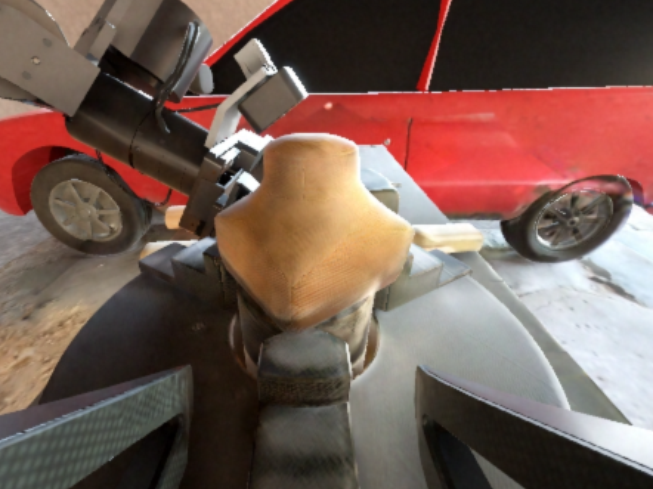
depth to the orange wooden block	83 millimetres
the orange wooden block grip opening	52 millimetres
